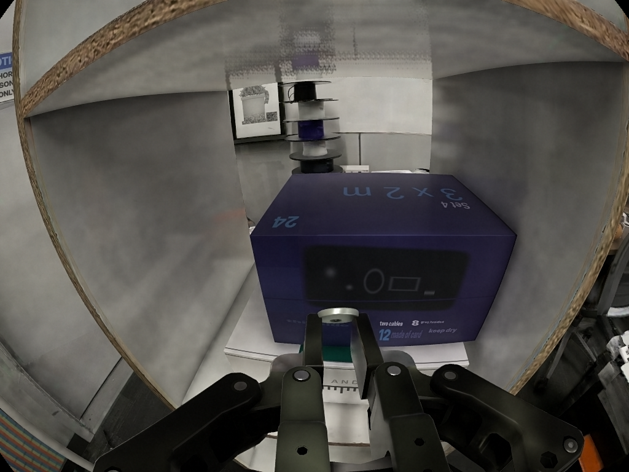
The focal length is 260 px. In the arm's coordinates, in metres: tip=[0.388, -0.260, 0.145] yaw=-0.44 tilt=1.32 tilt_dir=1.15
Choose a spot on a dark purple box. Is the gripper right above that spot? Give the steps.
Dark purple box: pixel (421, 257)
Spot straight below the gripper: (337, 431)
Error right in the image ~ 0.057 m
Error up in the image ~ 0.046 m
Image right, in the arm's axes = (cos(yaw), sin(yaw)) = (cos(-0.44), sin(-0.44)) = (0.905, -0.426)
Image up, in the arm's axes = (-sin(yaw), cos(yaw)) = (0.426, 0.905)
Move = error right * image right + error up * image up = 0.057 * (0.905, -0.426) + 0.046 * (0.426, 0.905) = (0.071, 0.017) m
New position = tip + move = (0.388, -0.260) + (0.071, 0.017) = (0.459, -0.243) m
Length of the move = sqrt(0.071**2 + 0.017**2) = 0.073 m
Lined up (within 0.02 m)? 0.073 >= 0.02, so no
